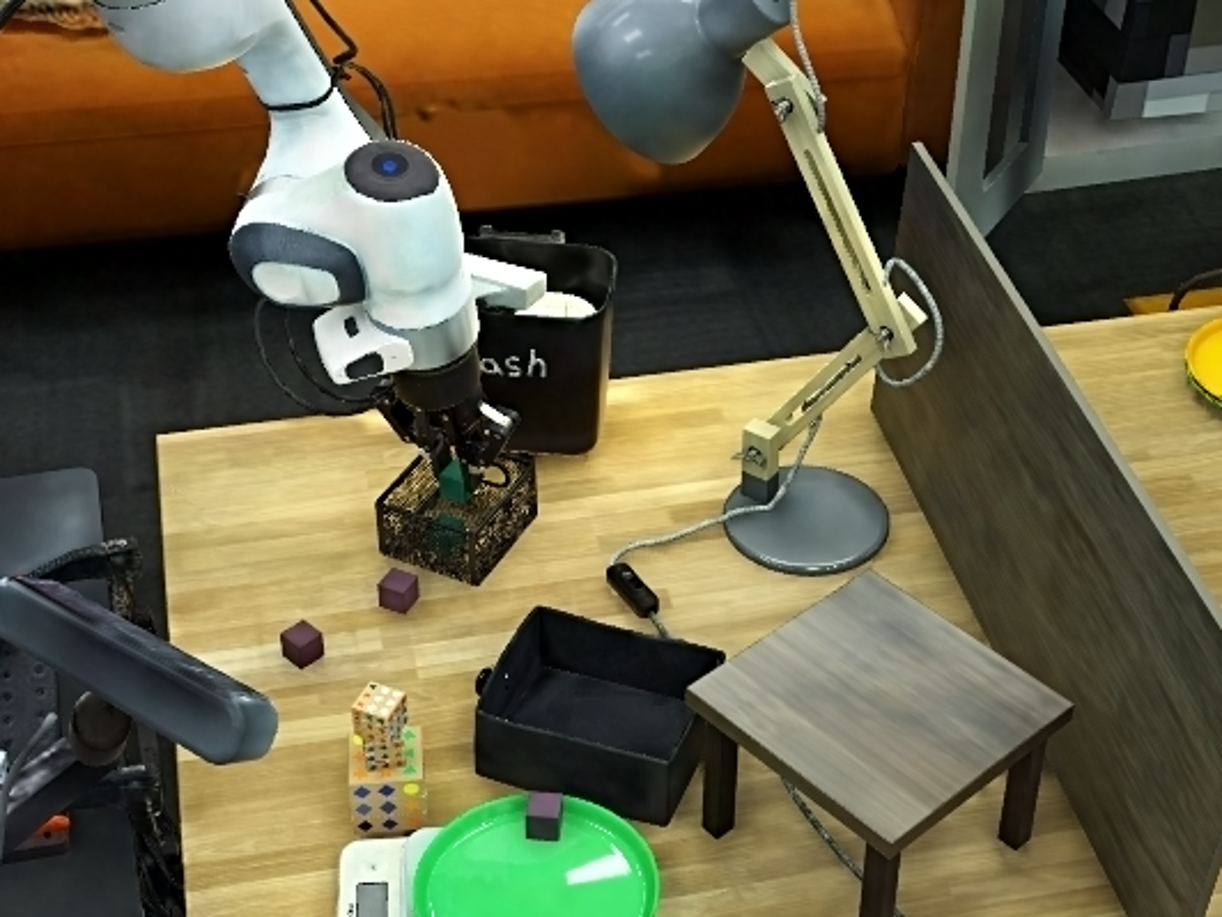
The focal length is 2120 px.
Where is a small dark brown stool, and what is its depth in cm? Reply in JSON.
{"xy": [949, 709], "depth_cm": 151.5}
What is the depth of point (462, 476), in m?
1.835
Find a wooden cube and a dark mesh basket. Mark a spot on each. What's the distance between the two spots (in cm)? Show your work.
Wooden cube: at (405, 787), depth ≈ 158.1 cm
Dark mesh basket: at (423, 522), depth ≈ 181.4 cm
Gap across the image ≈ 19.0 cm
Depth gap = 181.4 - 158.1 = 23.3 cm
Straight-line distance = sqrt(gap across the image^2 + depth gap^2) = sqrt(19.0^2 + 23.3^2) = 30.1 cm
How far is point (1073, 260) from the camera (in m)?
3.591
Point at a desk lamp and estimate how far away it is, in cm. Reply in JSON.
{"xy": [653, 99], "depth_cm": 168.6}
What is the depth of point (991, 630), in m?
1.775
